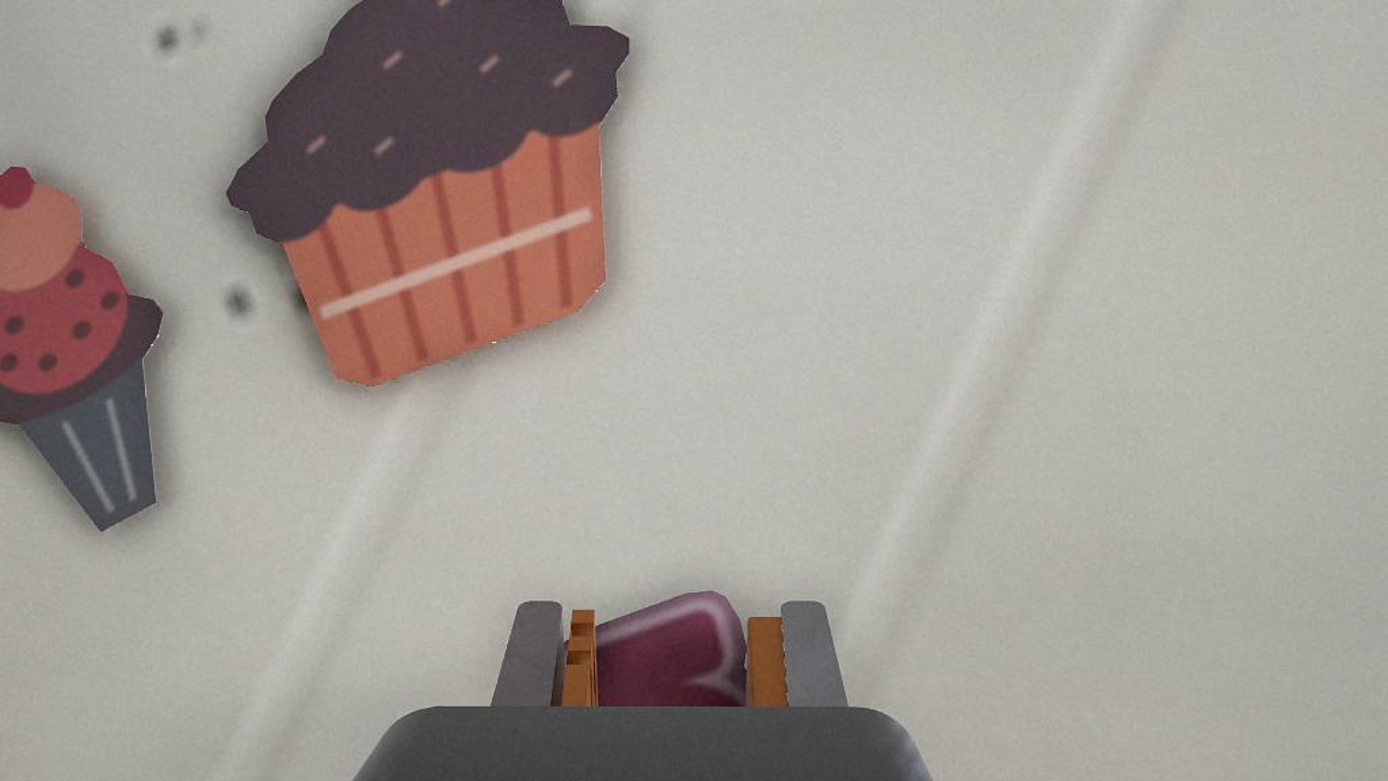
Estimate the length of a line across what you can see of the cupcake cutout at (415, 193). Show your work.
Physical size ≈ 4.7 cm
Endpoints: (225, 193), (601, 193)
Size in the image = 601 − 225 = 376 px
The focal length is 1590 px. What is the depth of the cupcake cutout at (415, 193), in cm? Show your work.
Depth = focal length × physical size ÷ size in the image = 1590 × 4.7 ÷ 376 = 19.9 cm
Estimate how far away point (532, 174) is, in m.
0.191
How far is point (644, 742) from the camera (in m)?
0.064
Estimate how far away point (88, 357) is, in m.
0.196
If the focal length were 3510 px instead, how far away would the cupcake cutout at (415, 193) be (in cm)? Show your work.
Depth = focal length × physical size ÷ size in the image = 3510 × 4.7 ÷ 376 = 43.9 cm
